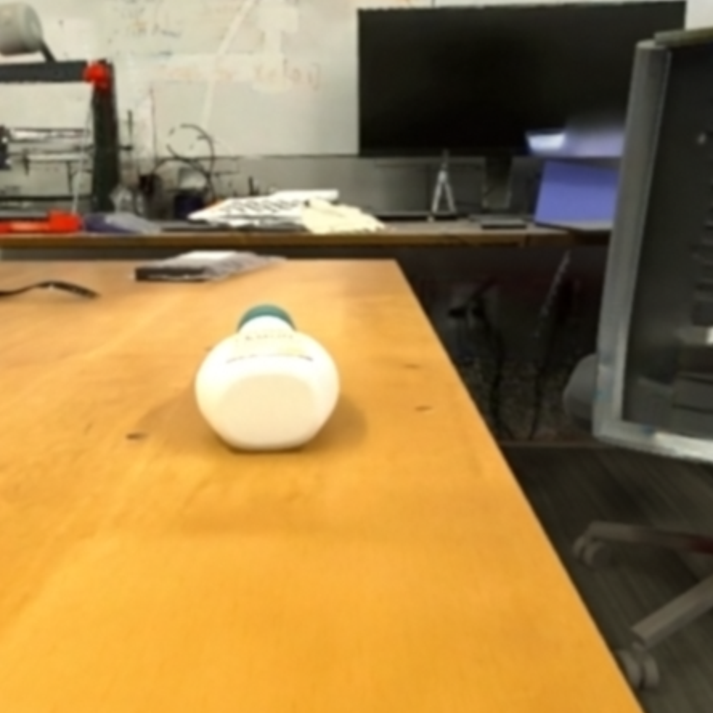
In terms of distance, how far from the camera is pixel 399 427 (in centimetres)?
31.1

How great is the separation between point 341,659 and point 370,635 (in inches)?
0.45

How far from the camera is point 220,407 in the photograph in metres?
0.272

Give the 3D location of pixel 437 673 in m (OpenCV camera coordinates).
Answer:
(0.017, 0.071, 0.158)

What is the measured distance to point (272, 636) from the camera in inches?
6.62

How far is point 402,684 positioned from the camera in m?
0.154

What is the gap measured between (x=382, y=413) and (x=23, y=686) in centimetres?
20.5

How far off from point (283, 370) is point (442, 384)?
0.424 feet

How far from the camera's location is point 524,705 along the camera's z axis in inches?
5.86

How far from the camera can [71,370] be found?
0.399 m

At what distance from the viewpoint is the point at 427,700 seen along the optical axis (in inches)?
5.87

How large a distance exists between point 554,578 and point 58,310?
0.506 m

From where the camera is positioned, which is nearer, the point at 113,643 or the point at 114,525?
the point at 113,643

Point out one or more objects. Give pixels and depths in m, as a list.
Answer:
- white bottle [265, 360]: 0.274 m
- clear plastic bag [164, 272]: 0.745 m

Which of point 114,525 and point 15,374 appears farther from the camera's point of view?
point 15,374

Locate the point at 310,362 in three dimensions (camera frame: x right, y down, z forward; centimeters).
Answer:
(-2.0, 0.2, 28.4)

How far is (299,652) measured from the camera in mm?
163
